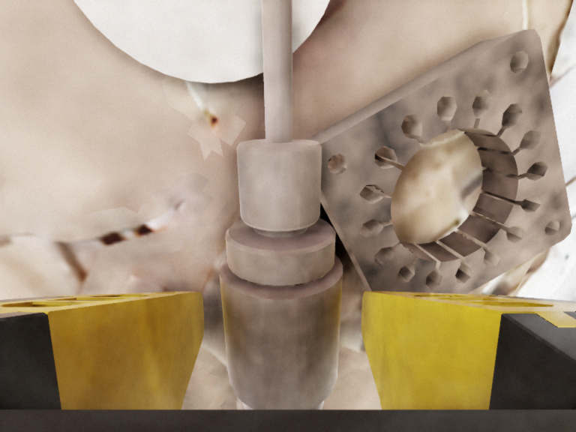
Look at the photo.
* **the armature located at (x=277, y=196) depth:** 8 cm
* **the brown square metal stator located at (x=493, y=85) depth value:** 9 cm
* **farthest of the surface at (x=71, y=278) and the surface at (x=259, y=184):** The surface at (x=71, y=278)
* **the surface at (x=303, y=110) depth estimate:** 10 cm
